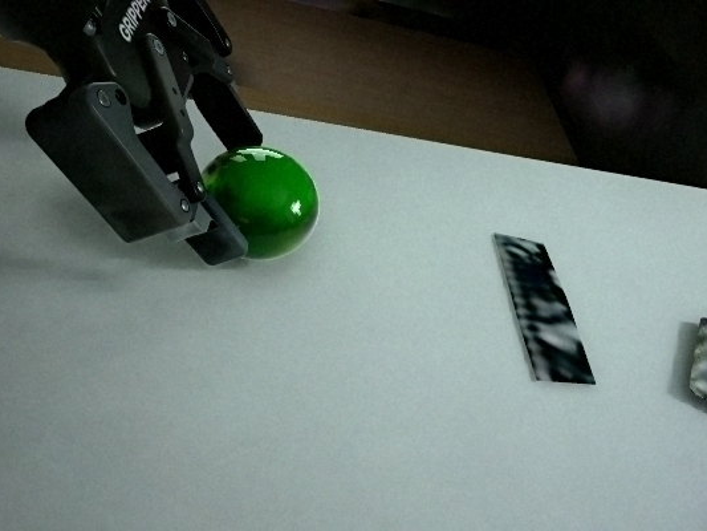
Query: Pick the nearer of the spot at (488, 514) and the dark strip @ (559, 335).
Result: the spot at (488, 514)
Query: Depth of the spot at (256, 43) from the viewer (cm)?
Result: about 194.8 cm
Query: Is the spot at (446, 153) more in the foreground than the spot at (519, 345)? (Y/N)
Result: N
Query: How far does the camera sit from the spot at (450, 77) (cm)?
Result: about 213.4 cm
Query: What's the distance from my viewpoint to the spot at (334, 294) (cm)?
Result: about 31.3 cm
Query: How far back from the lens is the spot at (198, 332) (cm)?
Result: about 27.6 cm
Query: How far is the dark strip @ (559, 335) away from the spot at (256, 43) (cm)?
Result: about 185.6 cm
